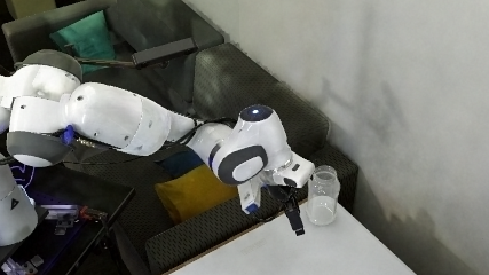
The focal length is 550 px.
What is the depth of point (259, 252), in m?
1.500
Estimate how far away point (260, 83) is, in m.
2.000
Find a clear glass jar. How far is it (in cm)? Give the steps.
Location: (317, 209)
Edge pixels: (320, 225), (325, 165)
Size in pixels = √((325 − 320)² + (225 − 165)²) = 60 px
Real size ≈ 17.5 cm
Depth = focal length × real size / size in pixels = 550 × 17.5 / 60 = 160.4 cm
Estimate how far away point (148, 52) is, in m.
1.408
